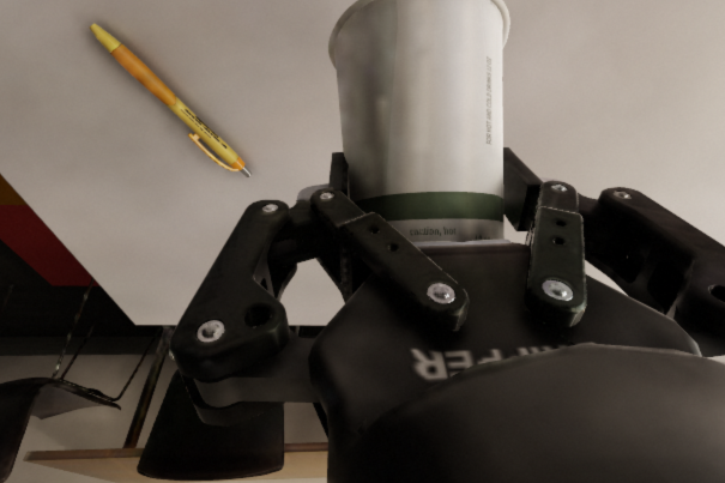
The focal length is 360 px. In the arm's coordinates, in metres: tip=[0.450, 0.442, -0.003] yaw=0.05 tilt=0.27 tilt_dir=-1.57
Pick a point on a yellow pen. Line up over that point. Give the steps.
Yellow pen: at (119, 52)
Going straight down, the gripper lands at: (403, 98)
Gap right in the image ≈ -0.172 m
Gap up in the image ≈ 0.018 m
Image right, in the arm's axes = (cos(yaw), sin(yaw)) = (cos(0.05), sin(0.05)) = (0.999, 0.050)
Image up, in the arm's axes = (-sin(yaw), cos(yaw)) = (-0.050, 0.999)
Move = gap right × image right + gap up × image up = -0.172 × (0.999, 0.050) + 0.018 × (-0.050, 0.999) = (-0.173, 0.009) m
Target = tip + move = (0.450, 0.442) + (-0.173, 0.009) = (0.277, 0.451) m
Length of the move = √((-0.173)² + 0.009²) = 0.173 m
Already lined up (within 0.02 m)? 0.173 ≥ 0.02, so no
